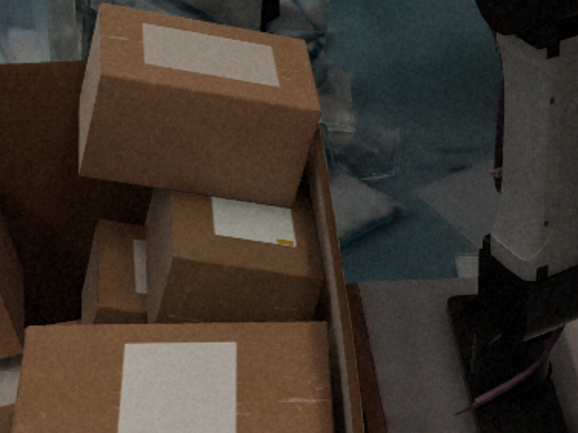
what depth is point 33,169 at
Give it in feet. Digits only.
5.2
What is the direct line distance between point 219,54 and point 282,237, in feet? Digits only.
0.6
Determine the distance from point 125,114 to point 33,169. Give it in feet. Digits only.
0.7
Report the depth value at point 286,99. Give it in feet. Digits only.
4.7
